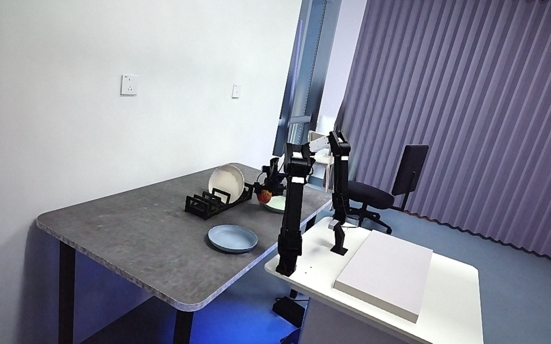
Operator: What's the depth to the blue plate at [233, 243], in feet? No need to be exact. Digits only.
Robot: 4
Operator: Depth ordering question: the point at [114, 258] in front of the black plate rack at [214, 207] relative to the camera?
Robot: yep
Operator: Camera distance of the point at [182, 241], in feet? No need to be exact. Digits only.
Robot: 4
